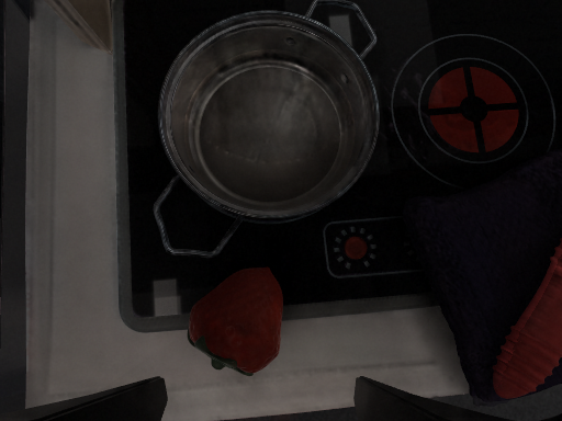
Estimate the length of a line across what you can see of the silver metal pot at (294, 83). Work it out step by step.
Physical size ≈ 10.0 cm
Edges: (159, 128), (378, 128)
Size in pixels = 378 - 159 = 219 px
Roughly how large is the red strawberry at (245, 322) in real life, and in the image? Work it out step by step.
Physical size ≈ 3.9 cm
Edges: (206, 354), (281, 294)
Size in pixels = sqrt((281 - 206)^2 + (354 - 294)^2) = 96 px
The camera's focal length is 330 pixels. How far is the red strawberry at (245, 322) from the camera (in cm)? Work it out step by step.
Depth = focal length * physical size / size in pixels = 330 * 3.9 / 96 = 13.4 cm
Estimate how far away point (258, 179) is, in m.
0.175
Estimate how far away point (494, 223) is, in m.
0.164
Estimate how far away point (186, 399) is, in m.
0.165
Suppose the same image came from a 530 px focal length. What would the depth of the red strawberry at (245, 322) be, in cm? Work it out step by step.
Depth = focal length * physical size / size in pixels = 530 * 3.9 / 96 = 21.5 cm
